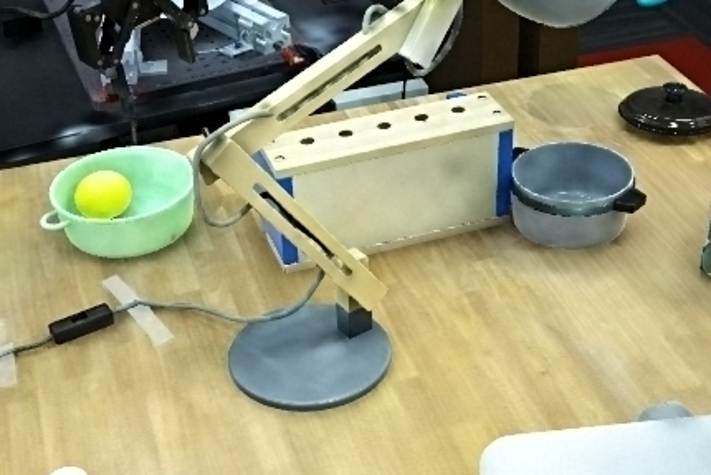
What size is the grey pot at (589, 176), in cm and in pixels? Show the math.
Physical size ≈ 13.3 cm
Edges: (510, 196), (646, 196)
Size in the image = 646 - 510 = 136 px
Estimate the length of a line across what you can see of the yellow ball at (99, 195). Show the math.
Physical size ≈ 5.9 cm
Edges: (74, 195), (130, 195)
Size in the image = 130 - 74 = 56 px
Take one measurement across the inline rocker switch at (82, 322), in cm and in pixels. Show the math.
Physical size ≈ 6.0 cm
Edges: (53, 334), (112, 312)
Size in the image = √((112 - 53)² + (334 - 312)²) = 63 px
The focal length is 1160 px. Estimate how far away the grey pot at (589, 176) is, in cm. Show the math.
Depth = focal length · physical size / size in the image = 1160 · 13.3 / 136 = 113.4 cm
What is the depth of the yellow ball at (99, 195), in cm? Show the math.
Depth = focal length · physical size / size in the image = 1160 · 5.9 / 56 = 122.2 cm
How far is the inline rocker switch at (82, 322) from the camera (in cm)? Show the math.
Depth = focal length · physical size / size in the image = 1160 · 6.0 / 63 = 110.5 cm
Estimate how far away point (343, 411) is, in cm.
100.5
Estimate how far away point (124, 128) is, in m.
1.458
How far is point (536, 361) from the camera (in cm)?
104.2
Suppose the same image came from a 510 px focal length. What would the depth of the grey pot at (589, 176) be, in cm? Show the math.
Depth = focal length · physical size / size in the image = 510 · 13.3 / 136 = 49.9 cm
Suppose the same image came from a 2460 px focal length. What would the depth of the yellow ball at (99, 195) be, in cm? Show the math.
Depth = focal length · physical size / size in the image = 2460 · 5.9 / 56 = 259.2 cm
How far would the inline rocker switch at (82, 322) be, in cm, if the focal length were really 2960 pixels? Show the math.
Depth = focal length · physical size / size in the image = 2960 · 6.0 / 63 = 281.9 cm
